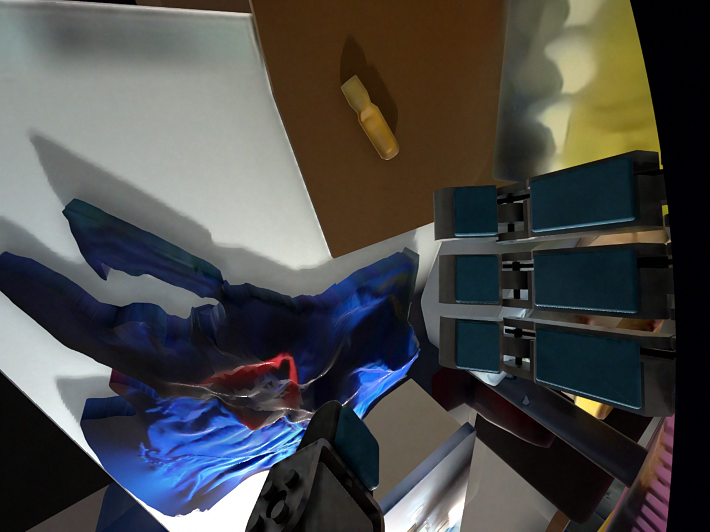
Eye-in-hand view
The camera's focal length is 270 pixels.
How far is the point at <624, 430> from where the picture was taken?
341 mm
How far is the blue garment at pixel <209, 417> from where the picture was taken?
187 mm
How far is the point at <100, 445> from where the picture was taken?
163 mm
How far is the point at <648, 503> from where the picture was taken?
208 mm
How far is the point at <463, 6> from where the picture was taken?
211 mm
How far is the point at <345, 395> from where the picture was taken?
226 mm
